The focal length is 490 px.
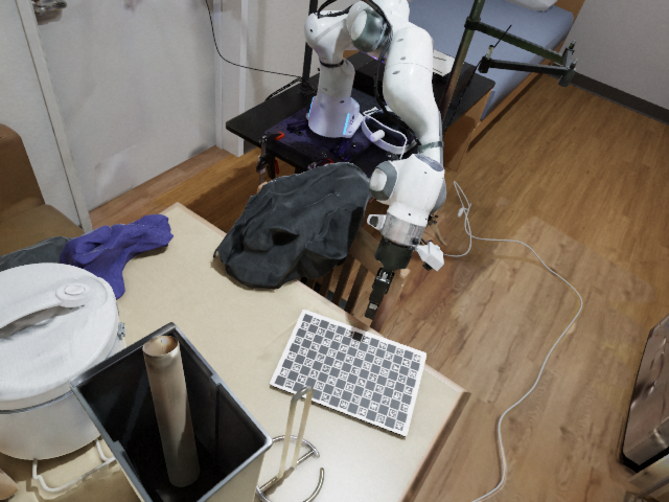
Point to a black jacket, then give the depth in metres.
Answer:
(302, 232), 1.154 metres

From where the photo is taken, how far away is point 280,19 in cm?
250.7

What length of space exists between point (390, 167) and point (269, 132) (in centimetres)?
79.0

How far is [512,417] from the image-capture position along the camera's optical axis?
1941 millimetres

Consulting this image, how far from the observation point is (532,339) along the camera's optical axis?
223.1 centimetres

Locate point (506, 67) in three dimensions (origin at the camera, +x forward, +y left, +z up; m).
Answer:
(1.297, -0.455, 0.485)

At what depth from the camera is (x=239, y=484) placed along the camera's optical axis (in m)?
0.614

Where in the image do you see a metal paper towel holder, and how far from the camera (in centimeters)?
(295, 463), 89.9 centimeters

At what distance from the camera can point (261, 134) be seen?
5.627 feet

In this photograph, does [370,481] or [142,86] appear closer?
[370,481]

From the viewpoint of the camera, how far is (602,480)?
71.67 inches

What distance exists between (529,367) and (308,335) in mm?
1400

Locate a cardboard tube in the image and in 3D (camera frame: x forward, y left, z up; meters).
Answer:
[188,468], at (0.709, 0.211, -0.314)

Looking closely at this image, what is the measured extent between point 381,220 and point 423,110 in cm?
27.4

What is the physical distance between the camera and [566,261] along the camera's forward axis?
2636 millimetres

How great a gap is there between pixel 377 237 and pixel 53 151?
148.3cm

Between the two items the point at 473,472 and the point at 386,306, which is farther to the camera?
the point at 473,472

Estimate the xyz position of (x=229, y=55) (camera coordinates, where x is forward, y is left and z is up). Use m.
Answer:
(2.422, 0.519, 0.962)

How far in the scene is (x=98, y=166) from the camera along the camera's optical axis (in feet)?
7.332

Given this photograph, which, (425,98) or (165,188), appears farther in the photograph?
(165,188)
